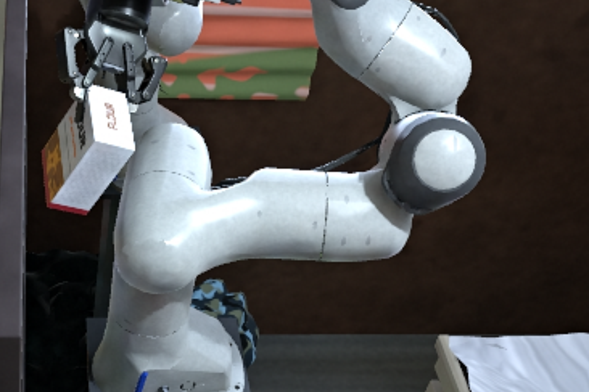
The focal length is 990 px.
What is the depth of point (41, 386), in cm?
224.9
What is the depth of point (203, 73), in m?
2.10
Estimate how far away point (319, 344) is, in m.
2.75
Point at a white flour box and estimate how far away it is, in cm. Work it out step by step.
Pixel: (87, 150)
Edge pixels: (50, 207), (125, 95)
Span in the image = sqrt((125 - 50)**2 + (207 - 95)**2) = 135 px
Actual span ~ 15.9 cm
Depth = focal length * actual span / span in the image = 990 * 15.9 / 135 = 116.6 cm
